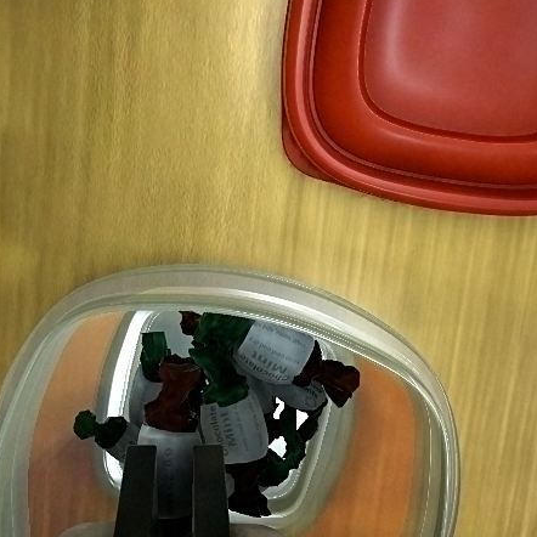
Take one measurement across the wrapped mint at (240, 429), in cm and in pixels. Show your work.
Real size ≈ 2.0 cm
Opposite edges: (204, 437), (265, 424)
Size in pixels = √((265 − 204)² + (437 − 424)²) = 62 px
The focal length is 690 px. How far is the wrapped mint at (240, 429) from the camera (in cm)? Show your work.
Depth = focal length × real size ÷ size in pixels = 690 × 2.0 ÷ 62 = 22.3 cm
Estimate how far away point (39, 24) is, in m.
0.225
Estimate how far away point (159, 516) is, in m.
0.167
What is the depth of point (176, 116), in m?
0.226
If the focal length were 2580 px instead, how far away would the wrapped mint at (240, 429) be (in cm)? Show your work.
Depth = focal length × real size ÷ size in pixels = 2580 × 2.0 ÷ 62 = 83.2 cm
